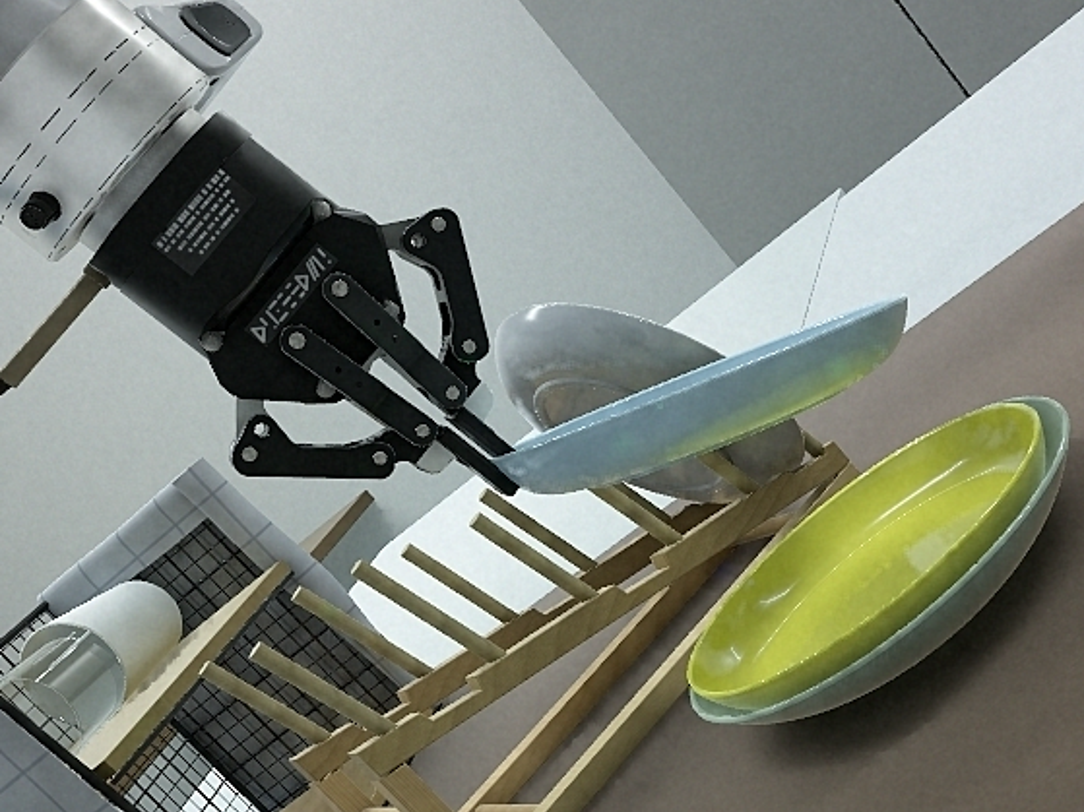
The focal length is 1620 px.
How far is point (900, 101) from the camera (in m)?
2.453
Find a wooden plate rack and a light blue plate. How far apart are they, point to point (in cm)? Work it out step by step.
Wooden plate rack: pixel (530, 650), depth ≈ 76.0 cm
Light blue plate: pixel (786, 369), depth ≈ 58.0 cm
Difference across the image ≈ 16.2 cm
Depth difference = 76.0 − 58.0 = 18.0 cm
Straight-line distance = √(difference across the image² + depth difference²) = √(16.2² + 18.0²) = 24.2 cm
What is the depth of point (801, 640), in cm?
68.8
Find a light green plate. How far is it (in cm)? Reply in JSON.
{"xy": [925, 636], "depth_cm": 58.9}
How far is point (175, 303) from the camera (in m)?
0.575
